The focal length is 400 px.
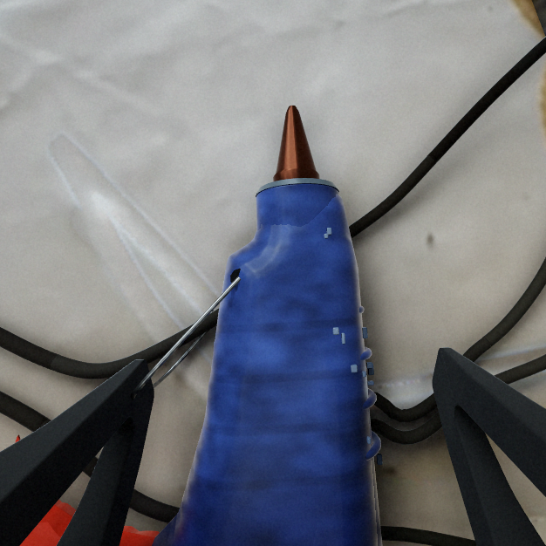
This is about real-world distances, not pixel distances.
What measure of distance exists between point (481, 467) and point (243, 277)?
0.071m

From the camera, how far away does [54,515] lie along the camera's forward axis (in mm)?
112

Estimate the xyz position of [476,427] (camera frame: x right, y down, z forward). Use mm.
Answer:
(50, 37, 96)

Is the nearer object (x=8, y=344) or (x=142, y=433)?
(x=142, y=433)

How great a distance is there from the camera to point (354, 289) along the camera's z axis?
0.105 m

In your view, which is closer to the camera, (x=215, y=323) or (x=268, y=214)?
(x=268, y=214)

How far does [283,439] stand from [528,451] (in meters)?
0.051

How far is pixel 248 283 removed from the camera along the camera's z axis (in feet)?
0.336

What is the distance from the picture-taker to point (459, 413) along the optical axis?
9.8cm

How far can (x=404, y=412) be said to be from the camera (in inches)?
4.93

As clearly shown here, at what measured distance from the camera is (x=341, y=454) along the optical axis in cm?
9.6

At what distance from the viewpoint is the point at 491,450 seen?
93mm

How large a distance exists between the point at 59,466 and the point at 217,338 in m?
0.043

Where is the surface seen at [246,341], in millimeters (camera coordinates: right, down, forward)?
(-6, 17, 99)

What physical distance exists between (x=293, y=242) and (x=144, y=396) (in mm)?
58

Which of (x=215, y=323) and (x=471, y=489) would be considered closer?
(x=471, y=489)

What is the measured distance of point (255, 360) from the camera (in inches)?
3.87
